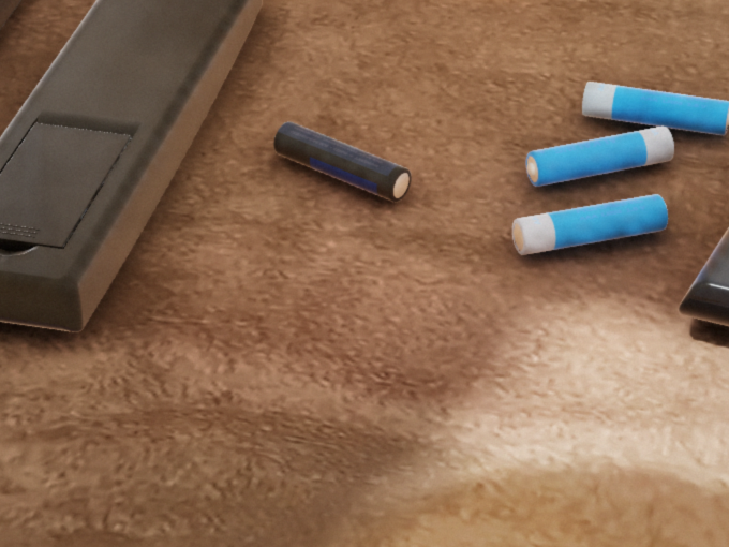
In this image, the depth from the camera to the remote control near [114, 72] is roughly 86.0 cm.
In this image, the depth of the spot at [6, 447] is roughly 73.5 cm.
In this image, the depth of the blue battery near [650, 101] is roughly 86.7 cm.
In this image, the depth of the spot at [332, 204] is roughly 83.4 cm.
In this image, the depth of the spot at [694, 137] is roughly 86.9 cm.
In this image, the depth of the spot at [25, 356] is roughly 76.8 cm.
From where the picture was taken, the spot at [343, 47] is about 91.2 cm away.
